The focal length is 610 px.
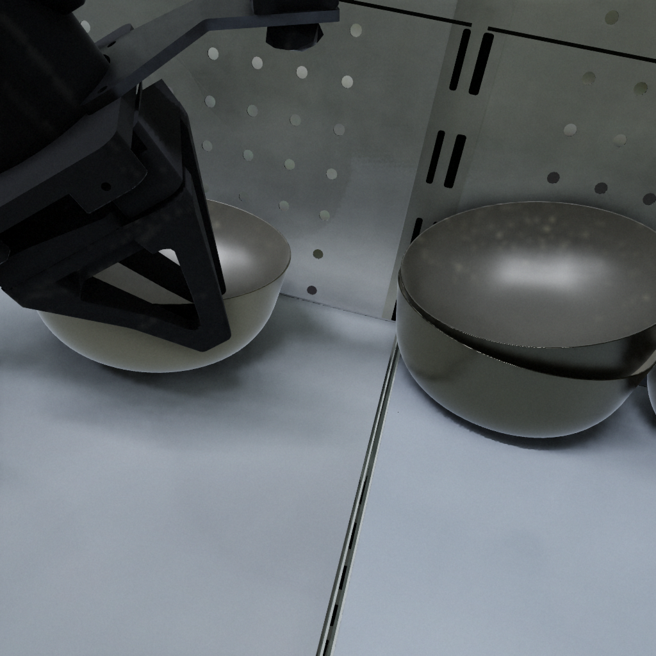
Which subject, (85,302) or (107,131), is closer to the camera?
(107,131)

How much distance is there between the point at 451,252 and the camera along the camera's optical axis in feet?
1.102

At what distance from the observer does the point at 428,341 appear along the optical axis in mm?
266

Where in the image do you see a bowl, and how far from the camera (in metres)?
[529,397], 0.250 metres

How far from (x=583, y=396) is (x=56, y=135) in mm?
212

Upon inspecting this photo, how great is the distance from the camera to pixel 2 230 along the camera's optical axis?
161 millimetres

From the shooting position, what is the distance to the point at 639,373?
0.835ft

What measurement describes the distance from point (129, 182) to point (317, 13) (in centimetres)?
7.4

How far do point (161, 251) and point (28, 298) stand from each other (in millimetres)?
157

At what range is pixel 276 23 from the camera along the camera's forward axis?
0.177 metres

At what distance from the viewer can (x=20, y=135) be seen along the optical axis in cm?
16.8

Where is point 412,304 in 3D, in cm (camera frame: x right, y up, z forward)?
(3.8, 1.1, 27.6)

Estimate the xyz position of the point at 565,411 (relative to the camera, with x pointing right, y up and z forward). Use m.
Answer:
(0.099, -0.035, 0.254)

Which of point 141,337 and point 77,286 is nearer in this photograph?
point 77,286

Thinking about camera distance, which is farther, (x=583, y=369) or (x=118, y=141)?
(x=583, y=369)

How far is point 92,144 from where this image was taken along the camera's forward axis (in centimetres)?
15.6

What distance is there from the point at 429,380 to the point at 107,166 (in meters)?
0.170

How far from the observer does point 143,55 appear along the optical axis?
0.577ft
